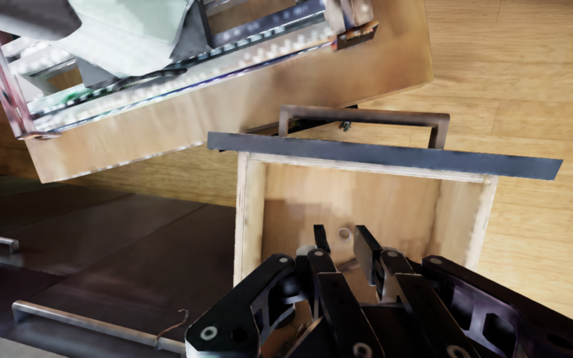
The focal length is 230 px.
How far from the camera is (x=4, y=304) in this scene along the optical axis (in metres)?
0.44

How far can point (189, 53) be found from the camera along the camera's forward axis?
0.26 meters

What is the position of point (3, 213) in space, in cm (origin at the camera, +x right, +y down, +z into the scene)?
(-101.7, 12.3, 83.0)

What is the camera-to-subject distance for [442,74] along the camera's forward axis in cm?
93.4

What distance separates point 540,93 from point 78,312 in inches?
60.88

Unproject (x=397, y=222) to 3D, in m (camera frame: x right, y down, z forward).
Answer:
(0.160, 0.063, 0.333)

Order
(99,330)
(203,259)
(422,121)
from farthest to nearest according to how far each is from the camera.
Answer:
(203,259), (99,330), (422,121)

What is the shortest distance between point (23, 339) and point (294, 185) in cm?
50.1

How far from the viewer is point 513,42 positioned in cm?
87.3

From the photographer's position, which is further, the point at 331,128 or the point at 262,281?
the point at 331,128

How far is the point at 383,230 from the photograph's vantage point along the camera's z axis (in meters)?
0.34

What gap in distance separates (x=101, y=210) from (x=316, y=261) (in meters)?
1.12

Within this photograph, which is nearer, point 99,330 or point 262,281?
point 262,281

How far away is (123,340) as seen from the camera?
15.07 inches

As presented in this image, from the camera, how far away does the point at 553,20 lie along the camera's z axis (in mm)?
841

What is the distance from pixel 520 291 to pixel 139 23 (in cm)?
155.9

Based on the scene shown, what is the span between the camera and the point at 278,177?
0.35 meters
